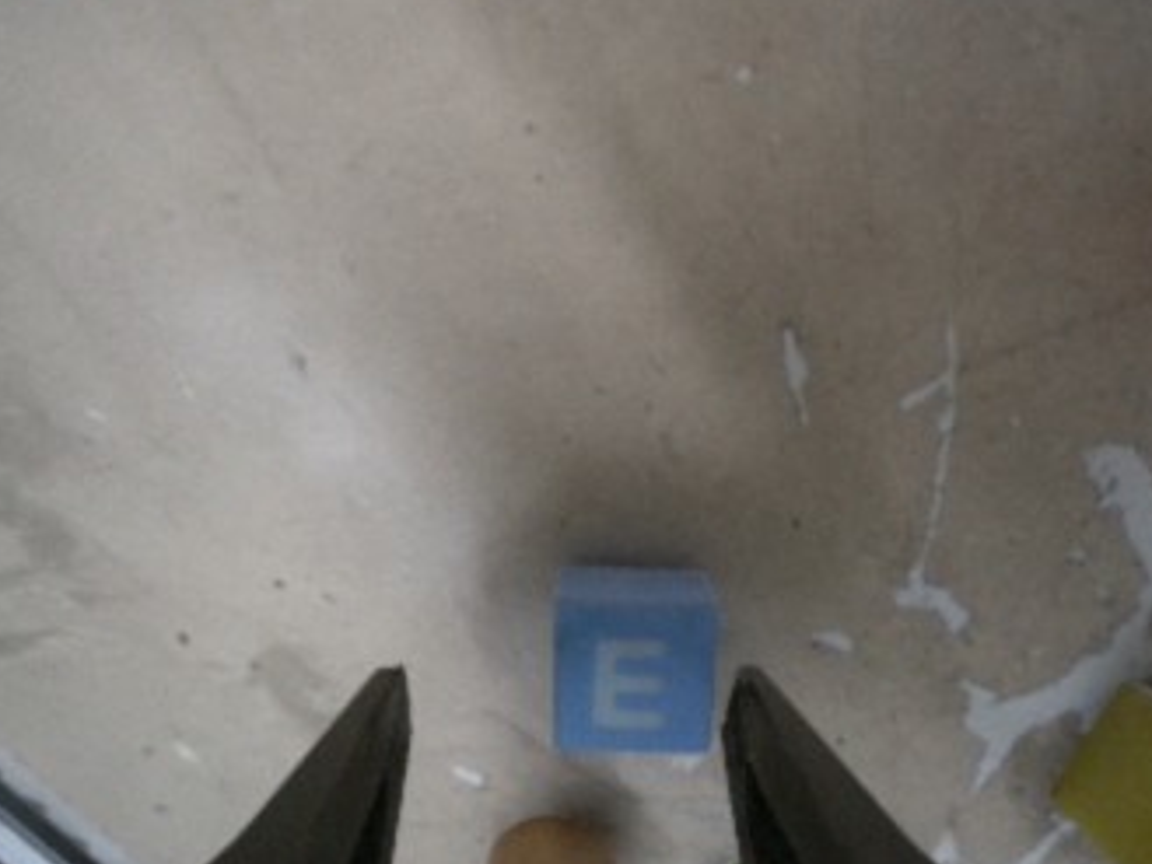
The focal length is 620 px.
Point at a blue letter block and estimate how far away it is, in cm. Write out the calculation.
Pixel: (660, 673)
Edges: (631, 751), (638, 570)
Size in pixels = sqrt((638 - 631)^2 + (751 - 570)^2) = 181 px
Real size ≈ 3.2 cm
Depth = focal length * real size / size in pixels = 620 * 3.2 / 181 = 11.0 cm
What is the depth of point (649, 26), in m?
0.097
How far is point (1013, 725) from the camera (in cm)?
12.5
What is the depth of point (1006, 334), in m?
0.107
